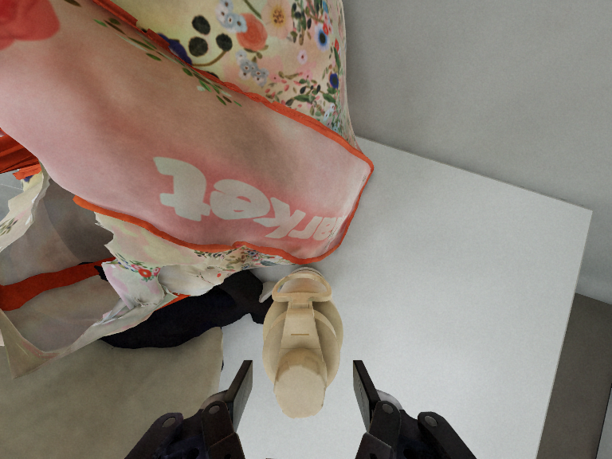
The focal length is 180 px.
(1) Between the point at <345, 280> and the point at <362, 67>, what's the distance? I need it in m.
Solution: ~0.375 metres
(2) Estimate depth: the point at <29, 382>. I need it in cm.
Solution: The depth is 19.6 centimetres.
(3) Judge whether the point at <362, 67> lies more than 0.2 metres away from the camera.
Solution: yes
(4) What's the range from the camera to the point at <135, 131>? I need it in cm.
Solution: Its depth is about 10.2 centimetres.
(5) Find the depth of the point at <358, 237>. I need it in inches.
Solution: About 15.6 inches.
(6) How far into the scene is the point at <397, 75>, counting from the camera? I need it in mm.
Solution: Looks like 269 millimetres.
